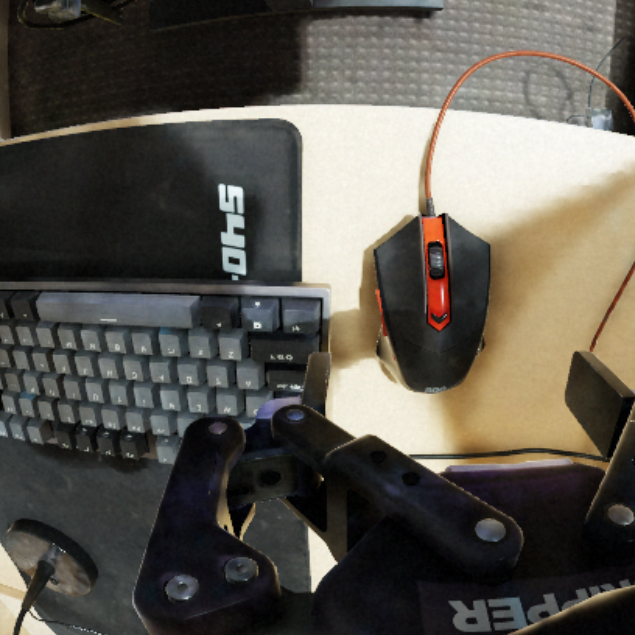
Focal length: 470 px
**camera to pixel (125, 388) distance pls
Reply in plain English.**
Roughly 28.7 cm from the viewpoint.

**how far is it pixel (408, 579) to pixel (357, 13)
Reply in plain English.**
Approximately 103.2 cm.

**Which is nearer in depth, pixel (357, 13) or pixel (234, 371)? Reply in plain English.**
Pixel (234, 371) is nearer the lens.

**the depth at pixel (505, 522)? Reply in plain English.**
I'd say 6.8 cm.

**Tell me by how much pixel (571, 92) is farther from the camera than pixel (203, 181). Reply in plain English.**
Close to 59.3 cm.

**From this vantage point, how far off is pixel (408, 579)? Reply in plain English.**
Close to 6.6 cm.

